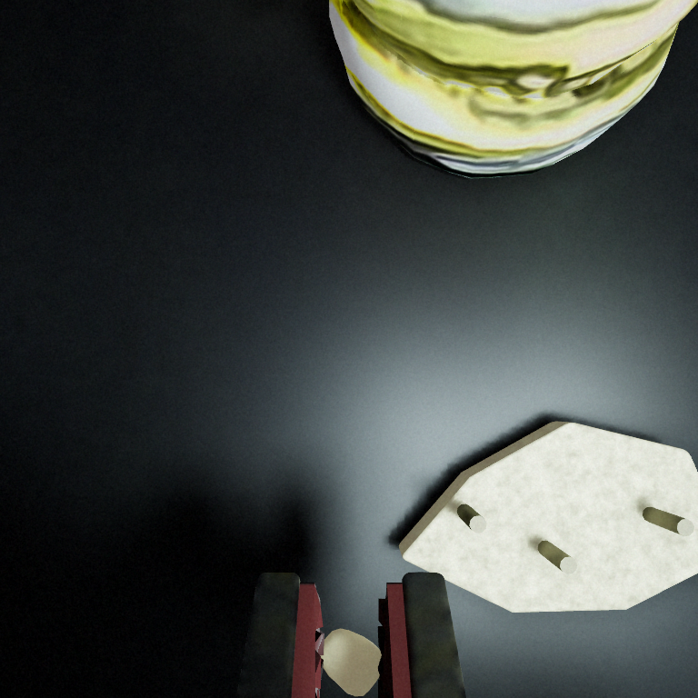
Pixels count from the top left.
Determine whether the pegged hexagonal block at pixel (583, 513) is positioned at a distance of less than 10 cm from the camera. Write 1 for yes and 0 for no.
0
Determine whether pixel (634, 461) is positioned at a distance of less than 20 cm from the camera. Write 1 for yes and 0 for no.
1
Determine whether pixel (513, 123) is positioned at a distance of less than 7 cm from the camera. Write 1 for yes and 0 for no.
0
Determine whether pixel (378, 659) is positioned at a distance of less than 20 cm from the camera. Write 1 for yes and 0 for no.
1
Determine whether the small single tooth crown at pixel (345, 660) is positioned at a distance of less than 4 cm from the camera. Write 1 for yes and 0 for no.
0
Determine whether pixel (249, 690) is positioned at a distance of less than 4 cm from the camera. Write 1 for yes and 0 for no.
0
